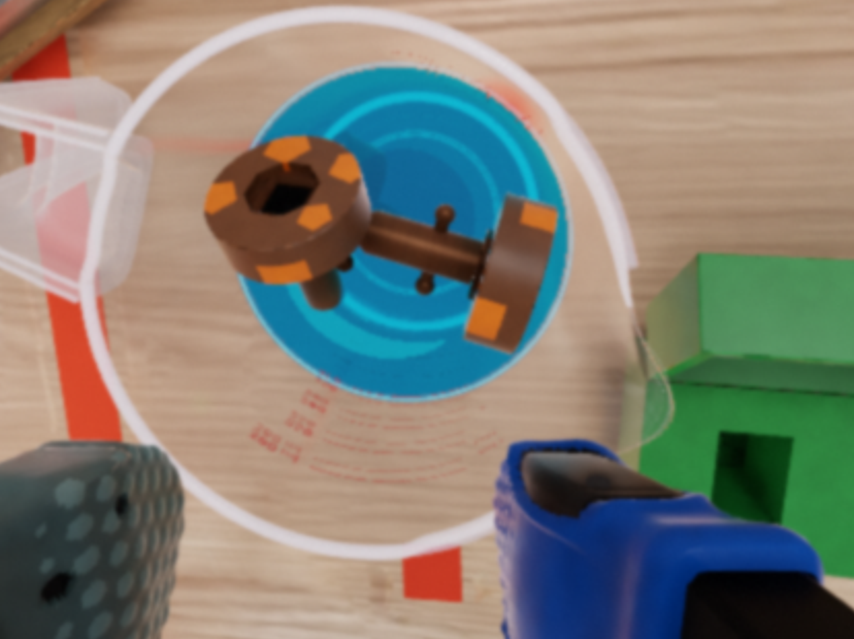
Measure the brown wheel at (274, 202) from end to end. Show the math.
Physical span ≈ 3.5 cm
Opposite edges: (216, 175), (360, 242)
Span in pixels = √((360 − 216)² + (242 − 175)²) = 159 px
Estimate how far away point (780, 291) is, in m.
0.116
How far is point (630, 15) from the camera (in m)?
0.170
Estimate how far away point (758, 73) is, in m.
0.168
